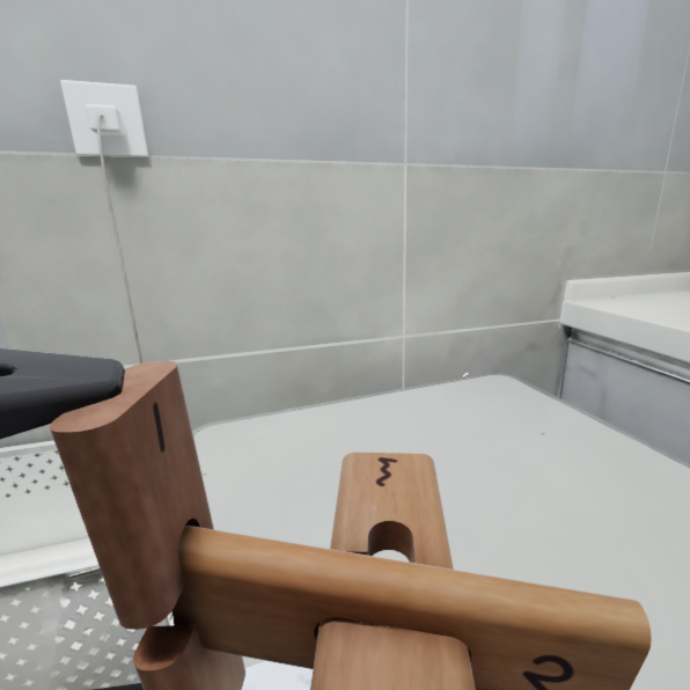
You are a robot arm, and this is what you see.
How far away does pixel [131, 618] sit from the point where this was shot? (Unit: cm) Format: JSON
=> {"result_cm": 7.6}
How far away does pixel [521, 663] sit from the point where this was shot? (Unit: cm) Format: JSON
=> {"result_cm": 7.6}
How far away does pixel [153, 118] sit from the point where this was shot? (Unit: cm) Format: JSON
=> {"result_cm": 65.2}
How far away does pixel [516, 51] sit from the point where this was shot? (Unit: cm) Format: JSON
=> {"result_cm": 75.6}
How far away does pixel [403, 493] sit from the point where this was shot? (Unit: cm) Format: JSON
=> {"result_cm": 11.5}
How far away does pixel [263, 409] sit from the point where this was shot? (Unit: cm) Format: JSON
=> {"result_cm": 80.1}
